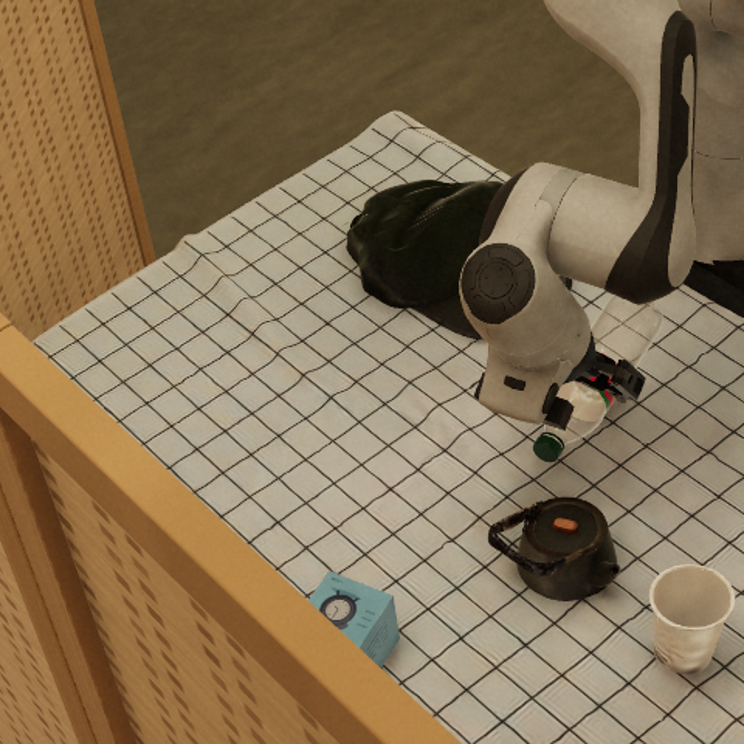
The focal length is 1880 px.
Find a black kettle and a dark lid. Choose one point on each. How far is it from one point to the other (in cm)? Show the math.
Black kettle: pixel (532, 561), depth: about 176.6 cm
Dark lid: pixel (563, 529), depth: about 181.3 cm
Offset across the image: about 4.8 cm
Depth offset = 181.3 - 176.6 = 4.7 cm
Straight-line distance = sqrt(offset across the image^2 + depth offset^2) = sqrt(4.8^2 + 4.7^2) = 6.7 cm
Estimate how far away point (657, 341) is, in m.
2.045
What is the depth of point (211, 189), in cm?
351.5
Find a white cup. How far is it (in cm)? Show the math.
Location: (692, 613)
Edge pixels: (692, 564), (692, 674)
Size in the image = 674 - 564 = 110 px
Physical size: about 10.4 cm
Depth = focal length * physical size / size in the image = 1880 * 10.4 / 110 = 177.7 cm
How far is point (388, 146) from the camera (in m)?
2.354
